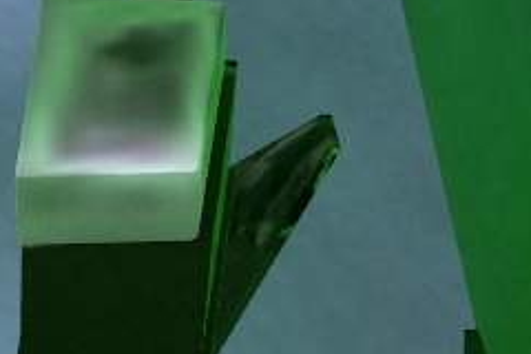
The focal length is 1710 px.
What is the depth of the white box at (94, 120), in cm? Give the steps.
Actual span ≈ 9.6 cm
Edge pixels: (24, 115), (214, 130)
Span in the image = √((214 - 24)² + (130 - 115)²) = 191 px
Depth = focal length · actual span / span in the image = 1710 · 9.6 / 191 = 85.9 cm
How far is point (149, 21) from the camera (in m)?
0.940
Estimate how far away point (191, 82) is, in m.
0.883
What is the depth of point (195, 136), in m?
0.839
